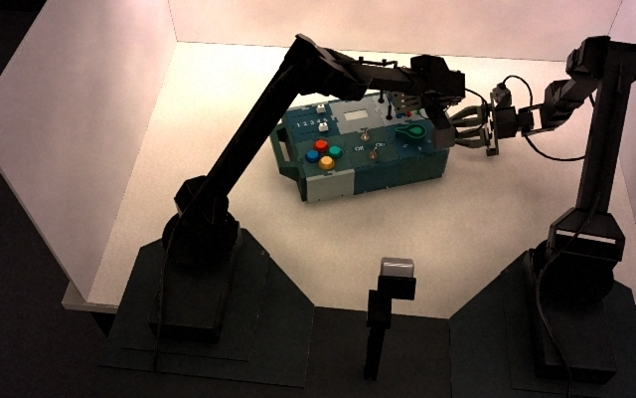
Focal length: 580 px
Checking pixel <83, 8> against pixel <503, 149>, the one with less depth is pixel <83, 8>.
Checking pixel <516, 147> against pixel <344, 333>, the one with less depth is pixel <344, 333>.
Checking pixel <375, 233> against pixel <34, 177>, the one with less depth is pixel <34, 177>.
